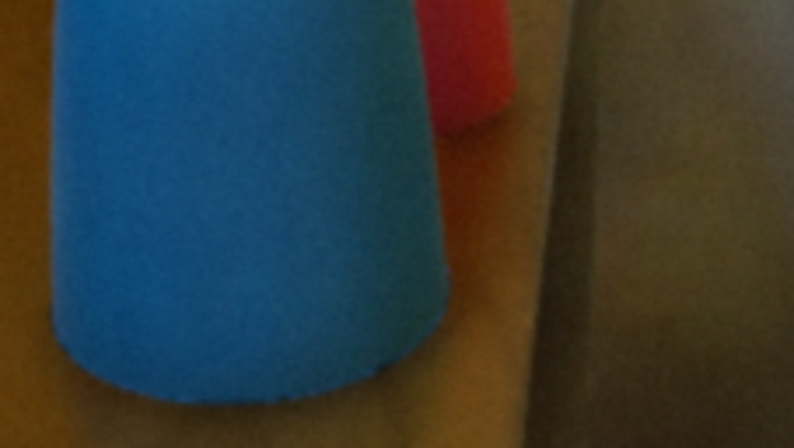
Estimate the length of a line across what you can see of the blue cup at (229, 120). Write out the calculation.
Physical size ≈ 6.4 cm
Endpoints: (53, 120), (430, 120)
Apparent size = 430 − 53 = 377 px
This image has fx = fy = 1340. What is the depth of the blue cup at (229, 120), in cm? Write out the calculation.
Depth = focal length × physical size / apparent size = 1340 × 6.4 / 377 = 22.7 cm
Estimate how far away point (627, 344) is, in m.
1.008
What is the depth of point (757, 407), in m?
1.012
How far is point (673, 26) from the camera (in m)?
0.914
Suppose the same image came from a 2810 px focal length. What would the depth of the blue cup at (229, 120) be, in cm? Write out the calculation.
Depth = focal length × physical size / apparent size = 2810 × 6.4 / 377 = 47.7 cm
